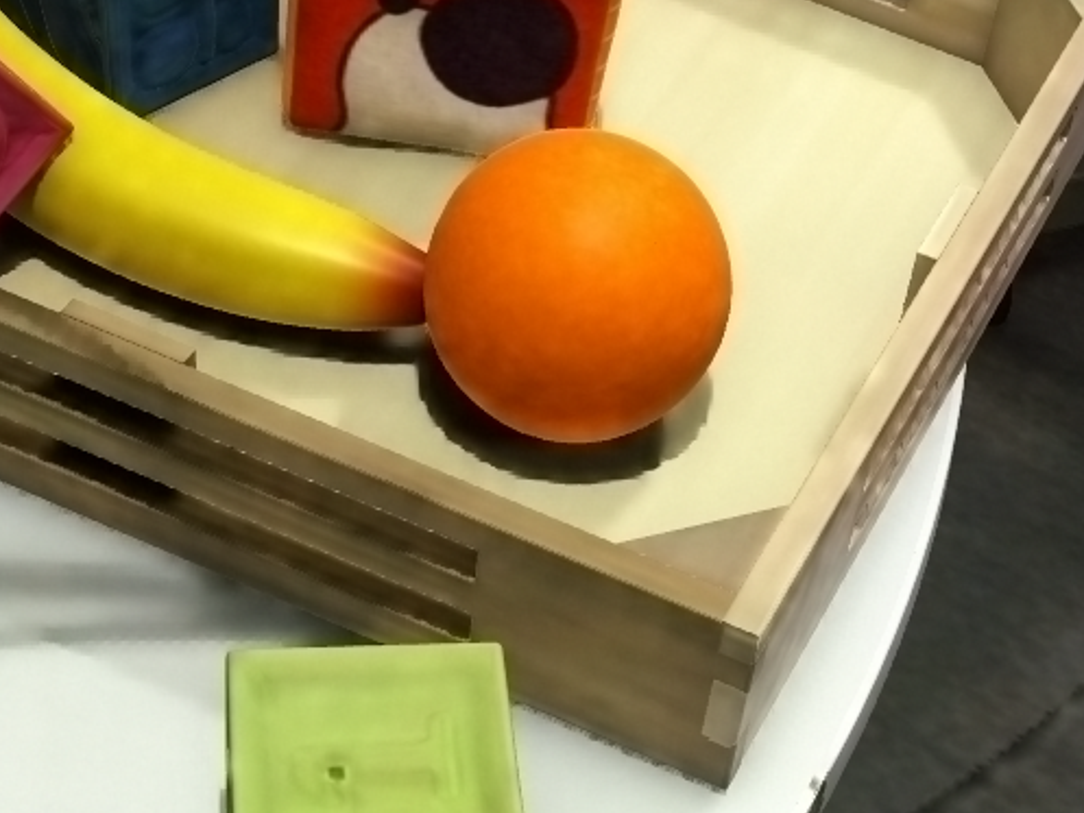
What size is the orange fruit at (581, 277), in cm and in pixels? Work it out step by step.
Actual span: about 7.1 cm
Endpoints: (508, 424), (647, 146)
Span in the image = sqrt((647 - 508)^2 + (424 - 146)^2) = 311 px
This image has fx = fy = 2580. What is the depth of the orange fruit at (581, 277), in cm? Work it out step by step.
Distance = focal length * actual span / span in the image = 2580 * 7.1 / 311 = 58.9 cm
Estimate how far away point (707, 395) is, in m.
0.63
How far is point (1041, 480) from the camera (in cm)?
168.7
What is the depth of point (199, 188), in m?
0.60
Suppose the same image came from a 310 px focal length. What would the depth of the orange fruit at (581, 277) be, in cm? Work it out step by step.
Distance = focal length * actual span / span in the image = 310 * 7.1 / 311 = 7.1 cm
